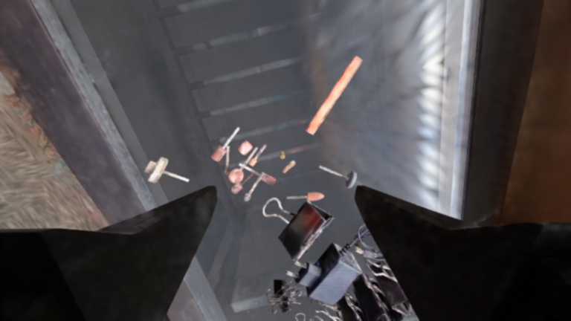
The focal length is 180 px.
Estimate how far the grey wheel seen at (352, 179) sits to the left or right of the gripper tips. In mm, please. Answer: right by 72 mm
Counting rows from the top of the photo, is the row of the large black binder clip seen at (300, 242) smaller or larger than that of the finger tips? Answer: larger
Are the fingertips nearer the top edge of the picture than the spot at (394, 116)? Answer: no
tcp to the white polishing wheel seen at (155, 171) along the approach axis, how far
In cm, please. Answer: around 5.9 cm
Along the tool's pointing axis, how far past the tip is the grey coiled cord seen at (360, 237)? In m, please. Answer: around 0.072 m
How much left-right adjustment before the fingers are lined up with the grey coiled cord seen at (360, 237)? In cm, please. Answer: right by 9.2 cm
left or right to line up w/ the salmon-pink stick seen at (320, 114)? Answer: right
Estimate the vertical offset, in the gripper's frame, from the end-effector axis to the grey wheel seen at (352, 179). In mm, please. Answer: down by 23 mm
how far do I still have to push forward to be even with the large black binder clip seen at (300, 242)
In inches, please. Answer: around 2.4 in
